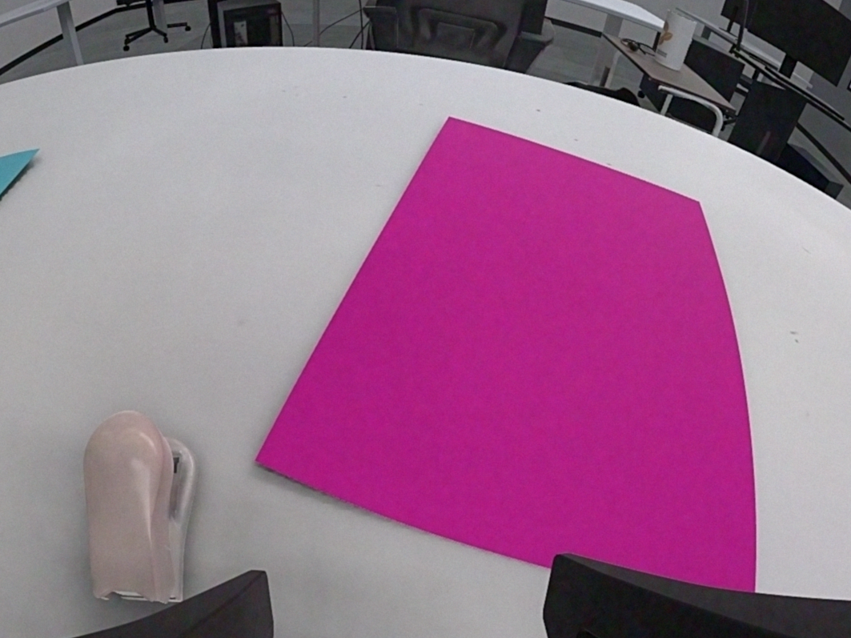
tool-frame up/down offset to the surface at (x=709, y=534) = Down: 4.0 centimeters.
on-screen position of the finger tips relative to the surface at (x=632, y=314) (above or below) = Below.
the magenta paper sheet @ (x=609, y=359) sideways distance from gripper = Right: 10.3 centimeters.
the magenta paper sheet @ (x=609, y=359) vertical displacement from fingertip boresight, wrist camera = Up: 2.3 centimeters.
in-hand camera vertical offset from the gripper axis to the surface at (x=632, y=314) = Up: 4.4 centimeters.
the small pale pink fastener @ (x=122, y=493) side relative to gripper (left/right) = Left.
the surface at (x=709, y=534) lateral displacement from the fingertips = Right: 13.2 centimeters.
